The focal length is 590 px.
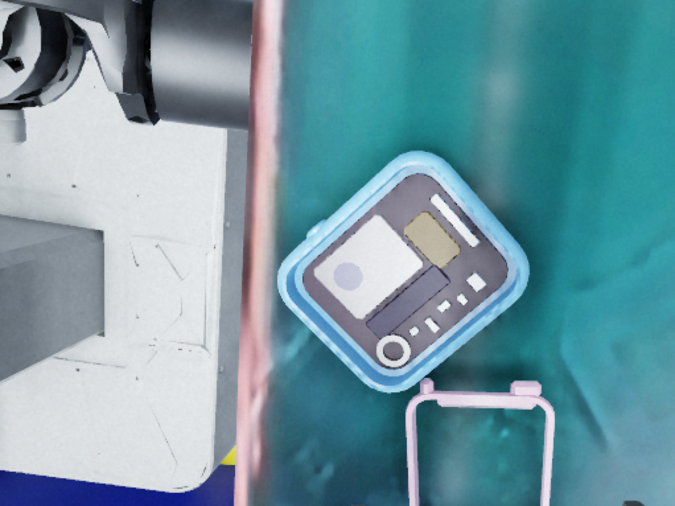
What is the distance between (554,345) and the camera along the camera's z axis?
0.129 m

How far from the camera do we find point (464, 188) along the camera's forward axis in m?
0.120

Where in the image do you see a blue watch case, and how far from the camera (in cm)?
[362, 283], 13.2 cm

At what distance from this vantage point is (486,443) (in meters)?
0.139

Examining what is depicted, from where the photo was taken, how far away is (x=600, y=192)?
0.120 m

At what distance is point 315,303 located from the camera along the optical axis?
0.138 m

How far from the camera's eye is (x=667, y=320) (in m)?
0.121

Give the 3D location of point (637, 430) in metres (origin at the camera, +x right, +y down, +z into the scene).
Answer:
(0.073, 0.043, 0.128)

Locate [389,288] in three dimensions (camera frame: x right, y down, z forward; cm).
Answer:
(1.3, 0.8, 13.1)

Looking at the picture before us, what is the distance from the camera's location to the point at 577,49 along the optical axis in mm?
116

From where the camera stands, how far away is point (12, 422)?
0.823 metres
